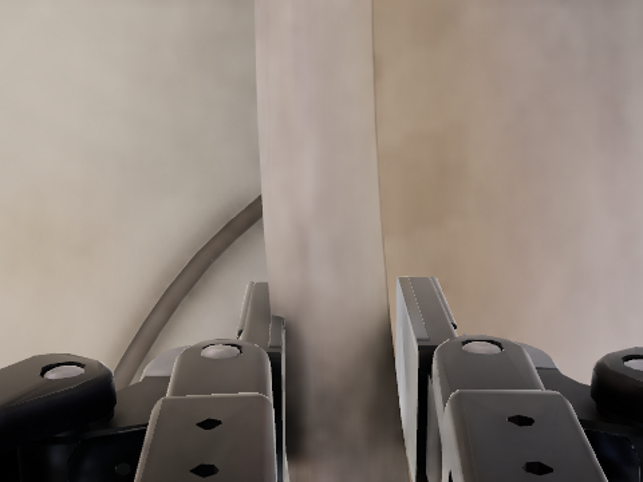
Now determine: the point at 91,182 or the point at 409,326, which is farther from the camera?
the point at 91,182
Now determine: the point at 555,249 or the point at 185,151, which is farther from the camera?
the point at 555,249
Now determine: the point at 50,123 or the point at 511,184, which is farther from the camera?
the point at 511,184
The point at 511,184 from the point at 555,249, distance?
3.2 cm
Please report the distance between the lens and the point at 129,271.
25.0 cm
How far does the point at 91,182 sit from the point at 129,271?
2.6 cm
